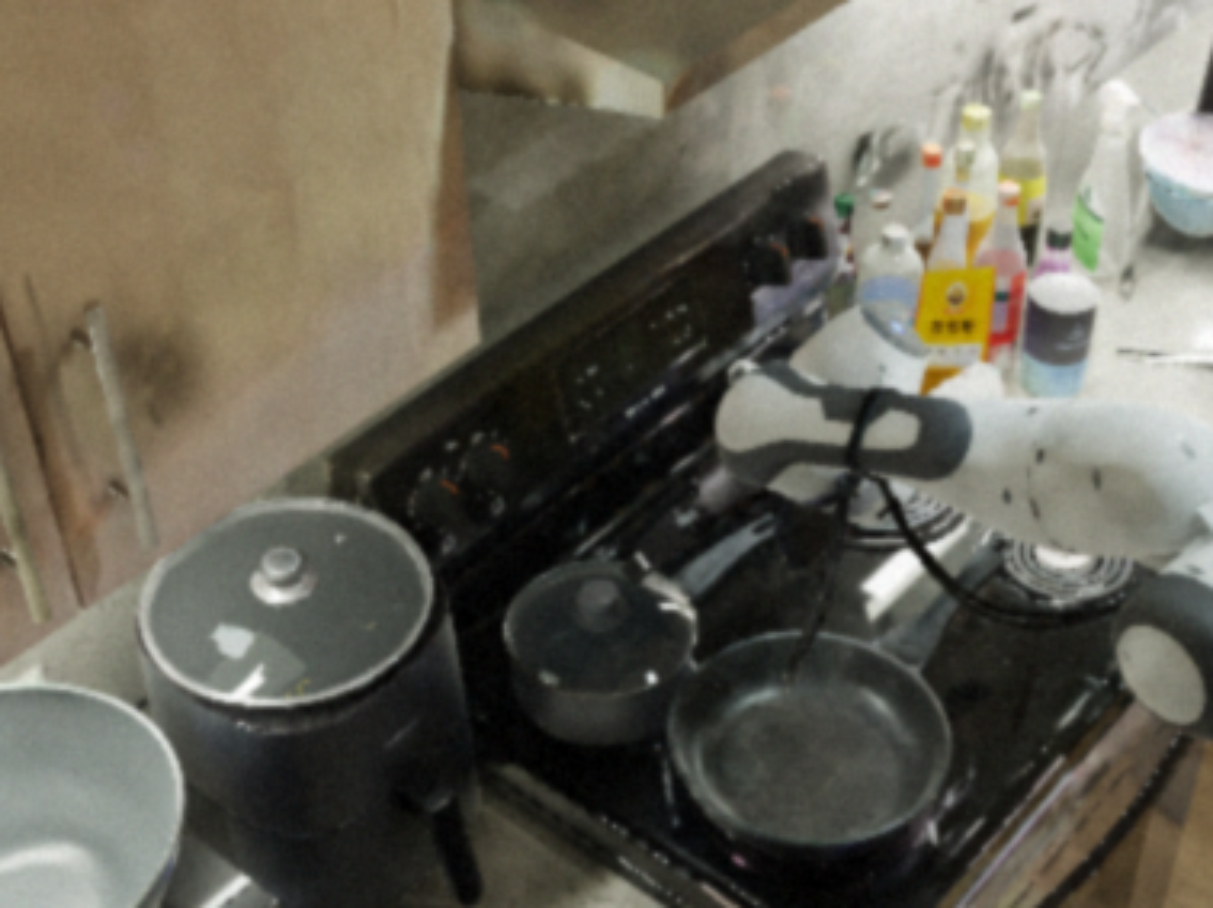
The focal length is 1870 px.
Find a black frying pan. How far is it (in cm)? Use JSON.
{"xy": [736, 755], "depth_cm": 185.0}
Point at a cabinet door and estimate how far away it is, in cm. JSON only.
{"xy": [178, 306], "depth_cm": 126.0}
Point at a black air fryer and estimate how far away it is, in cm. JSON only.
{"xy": [341, 755], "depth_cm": 164.3}
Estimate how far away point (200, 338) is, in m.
1.288
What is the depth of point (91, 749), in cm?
151.1
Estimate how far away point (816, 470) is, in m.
1.461
